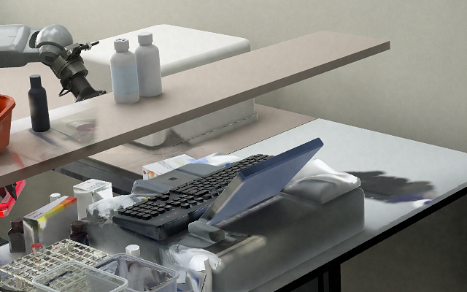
real length of the small white bottle near [123, 60]:
0.10 m
length of the dark bottle near [40, 93]:
0.10 m
the dark bottle near [40, 93] distance from lens:
1.70 m
